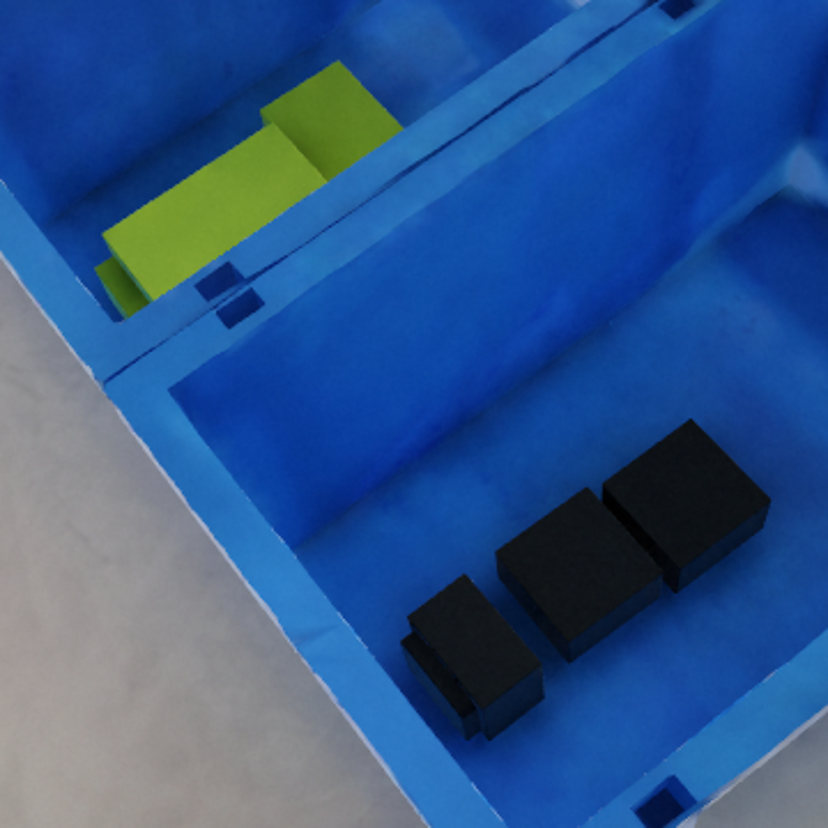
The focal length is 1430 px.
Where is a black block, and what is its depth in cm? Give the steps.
Location: (686, 481)
Endpoints: (648, 451), (727, 553)
Span in the image = √((727 − 648)² + (553 − 451)²) = 129 px
Actual span ≈ 3.5 cm
Distance from the camera = focal length × actual span ÷ span in the image = 1430 × 3.5 ÷ 129 = 38.8 cm
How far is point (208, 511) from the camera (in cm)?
30.7
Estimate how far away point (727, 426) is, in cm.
41.6
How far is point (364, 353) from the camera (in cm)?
36.5
